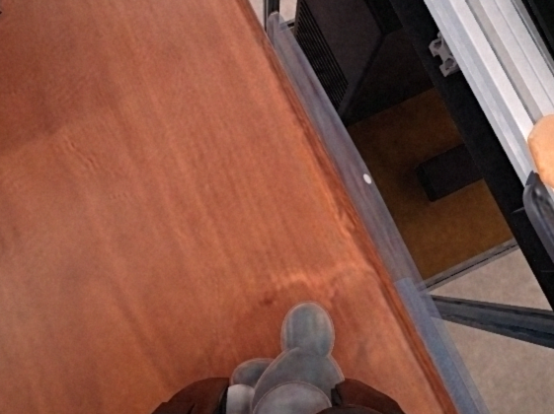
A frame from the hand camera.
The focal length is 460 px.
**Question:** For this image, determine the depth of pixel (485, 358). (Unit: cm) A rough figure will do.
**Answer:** It's roughly 84 cm from the lens.

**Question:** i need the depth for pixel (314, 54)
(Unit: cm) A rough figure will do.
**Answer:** I'd estimate 63 cm.

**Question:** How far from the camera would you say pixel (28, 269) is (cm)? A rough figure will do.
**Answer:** It's about 19 cm away.

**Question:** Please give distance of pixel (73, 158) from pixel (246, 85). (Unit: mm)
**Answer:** The distance is about 82 mm.

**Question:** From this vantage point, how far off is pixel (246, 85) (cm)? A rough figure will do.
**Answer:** Approximately 21 cm.

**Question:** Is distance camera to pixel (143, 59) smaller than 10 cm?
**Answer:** Nope.

